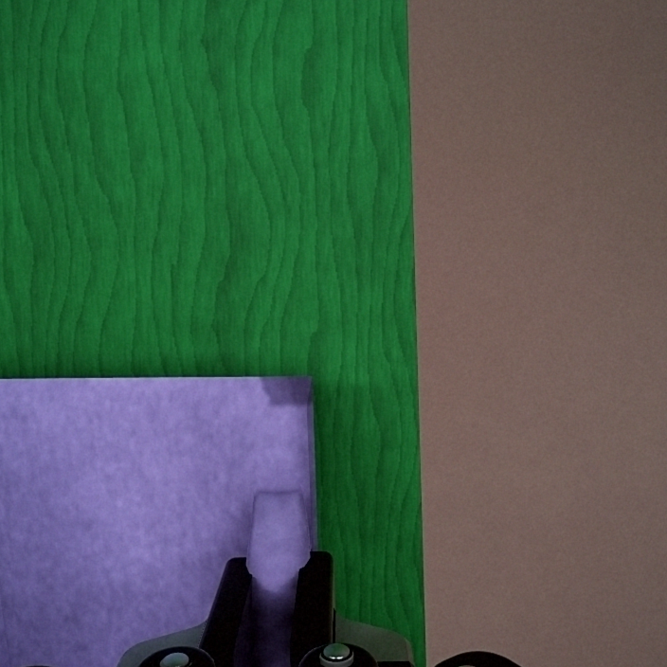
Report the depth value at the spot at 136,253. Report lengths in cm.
18.2 cm
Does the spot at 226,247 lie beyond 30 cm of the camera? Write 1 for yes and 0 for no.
0
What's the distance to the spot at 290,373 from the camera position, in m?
0.186 m
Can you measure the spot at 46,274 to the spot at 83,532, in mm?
60 mm
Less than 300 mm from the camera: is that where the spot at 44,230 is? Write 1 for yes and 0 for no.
1
